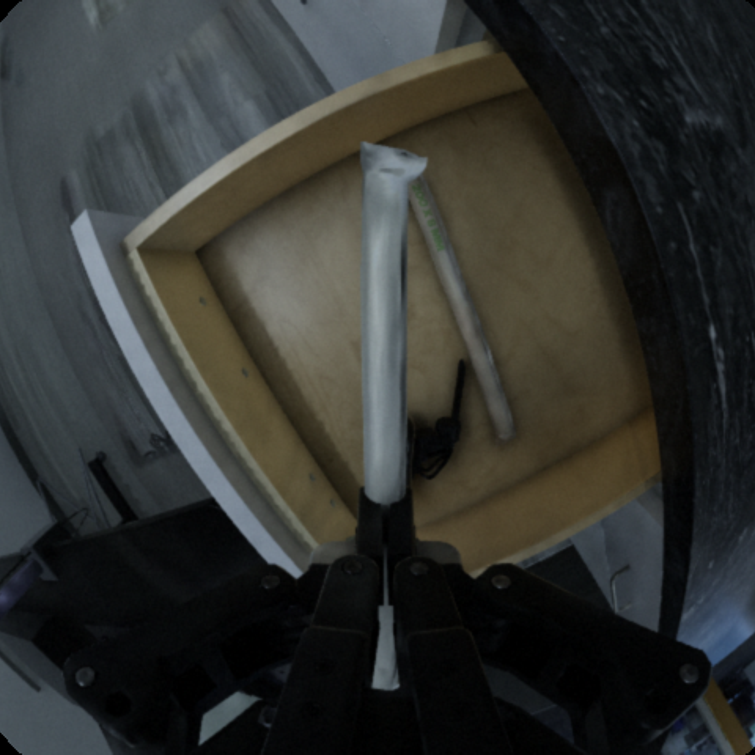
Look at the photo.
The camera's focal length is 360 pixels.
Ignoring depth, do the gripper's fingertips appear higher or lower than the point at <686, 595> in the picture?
higher

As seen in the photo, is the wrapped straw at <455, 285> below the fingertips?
no

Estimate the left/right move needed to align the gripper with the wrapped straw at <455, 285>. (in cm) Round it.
5 right

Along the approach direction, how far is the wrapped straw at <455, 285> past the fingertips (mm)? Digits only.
160

